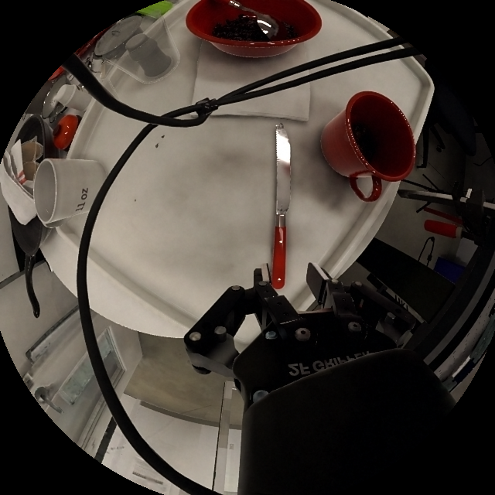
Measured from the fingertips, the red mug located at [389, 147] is 8 in away.
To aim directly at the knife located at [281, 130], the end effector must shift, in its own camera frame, up.
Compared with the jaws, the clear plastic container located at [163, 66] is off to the left.
